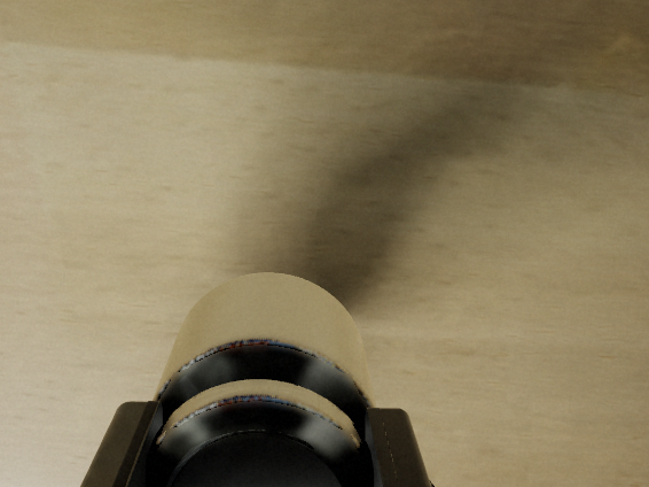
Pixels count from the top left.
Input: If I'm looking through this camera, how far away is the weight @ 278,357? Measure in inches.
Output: 5.2 in.
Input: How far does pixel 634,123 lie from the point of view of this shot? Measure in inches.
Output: 7.7 in.
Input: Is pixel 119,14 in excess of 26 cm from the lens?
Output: No.
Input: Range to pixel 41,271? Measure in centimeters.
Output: 19.7 cm.
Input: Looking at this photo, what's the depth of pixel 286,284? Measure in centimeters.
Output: 16.3 cm.
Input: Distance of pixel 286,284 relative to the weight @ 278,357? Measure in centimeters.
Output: 3.3 cm.
